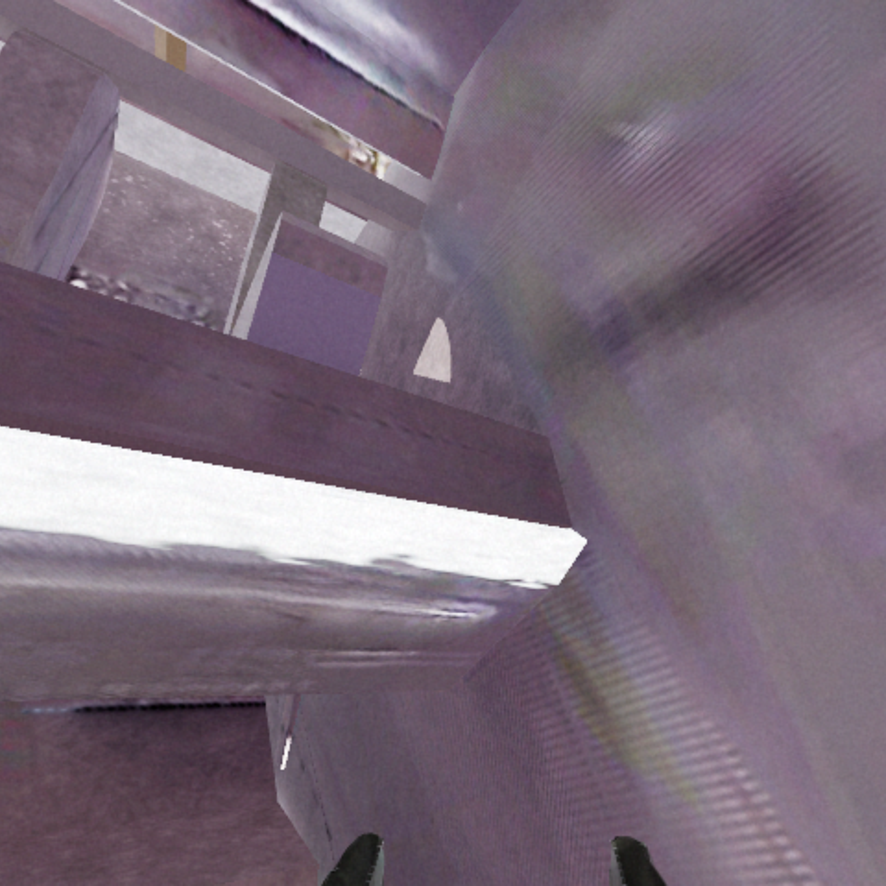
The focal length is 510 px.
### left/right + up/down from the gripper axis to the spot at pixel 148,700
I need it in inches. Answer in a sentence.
You'd move 10.6 in left and 7.8 in down.

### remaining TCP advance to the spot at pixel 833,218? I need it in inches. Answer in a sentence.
That'd be 3.0 in.

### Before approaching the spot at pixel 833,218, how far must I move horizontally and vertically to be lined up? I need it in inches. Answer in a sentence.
I'd say 3.3 in right and 4.3 in up.

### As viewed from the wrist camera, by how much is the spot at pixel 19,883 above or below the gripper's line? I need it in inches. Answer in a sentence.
I'd say 6.4 in down.

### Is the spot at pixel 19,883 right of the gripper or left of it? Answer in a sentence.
That's left.

